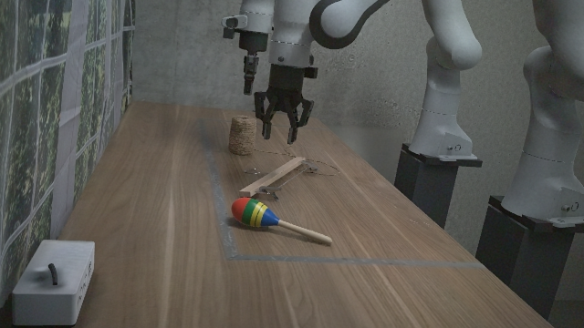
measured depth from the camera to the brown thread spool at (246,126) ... 136.5 cm
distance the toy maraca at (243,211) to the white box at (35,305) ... 40.8 cm
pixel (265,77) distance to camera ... 201.9 cm
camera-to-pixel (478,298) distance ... 80.3 cm
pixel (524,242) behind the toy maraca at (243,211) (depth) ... 22.9 cm
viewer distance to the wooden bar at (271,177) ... 119.0 cm
